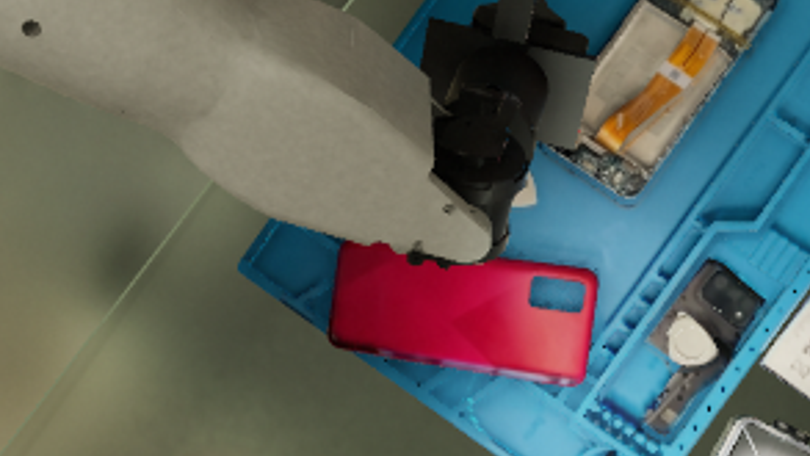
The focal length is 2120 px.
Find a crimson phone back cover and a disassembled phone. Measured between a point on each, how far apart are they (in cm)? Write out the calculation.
Crimson phone back cover: at (554, 349), depth ~ 135.6 cm
Disassembled phone: at (684, 70), depth ~ 136.2 cm
Offset across the image ~ 19.8 cm
Depth offset = 136.2 - 135.6 = 0.6 cm
Straight-line distance = sqrt(offset across the image**2 + depth offset**2) = sqrt(19.8**2 + 0.6**2) = 19.8 cm
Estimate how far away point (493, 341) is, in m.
1.363
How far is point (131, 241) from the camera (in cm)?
218.4
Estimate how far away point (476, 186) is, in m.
1.150
